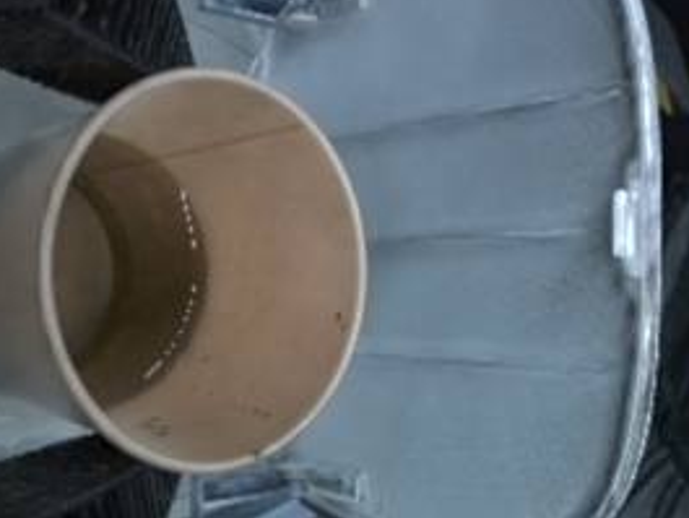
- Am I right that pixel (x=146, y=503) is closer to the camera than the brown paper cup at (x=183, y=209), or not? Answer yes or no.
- yes
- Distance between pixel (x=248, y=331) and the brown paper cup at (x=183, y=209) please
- 34 mm
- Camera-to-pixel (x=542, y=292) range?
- 201 mm
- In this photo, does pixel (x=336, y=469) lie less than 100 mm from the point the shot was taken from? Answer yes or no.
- no
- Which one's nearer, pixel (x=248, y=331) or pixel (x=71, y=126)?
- pixel (x=71, y=126)
